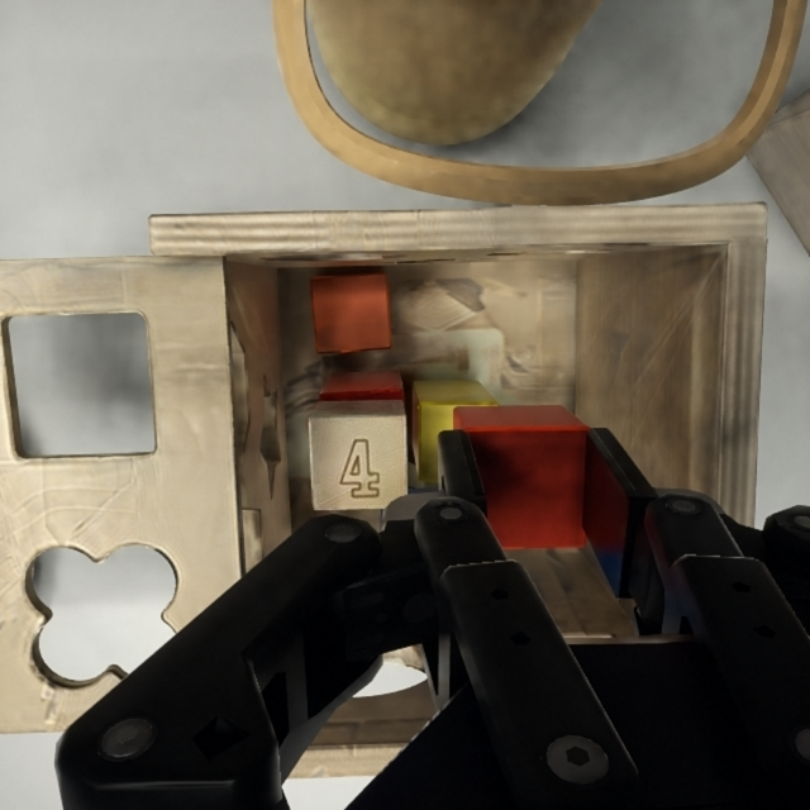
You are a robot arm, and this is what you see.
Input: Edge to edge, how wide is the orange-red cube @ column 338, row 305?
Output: The width of the orange-red cube @ column 338, row 305 is 2.9cm.
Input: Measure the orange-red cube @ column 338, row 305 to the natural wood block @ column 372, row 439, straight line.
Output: Between the orange-red cube @ column 338, row 305 and the natural wood block @ column 372, row 439, the distance is 7.0cm.
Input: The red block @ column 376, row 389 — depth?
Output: Measured from the camera, the red block @ column 376, row 389 is 25.3cm away.
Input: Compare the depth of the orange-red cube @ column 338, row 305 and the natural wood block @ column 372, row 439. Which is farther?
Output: Comparing the natural wood block @ column 372, row 439 and the orange-red cube @ column 338, row 305, the more distant object is the orange-red cube.
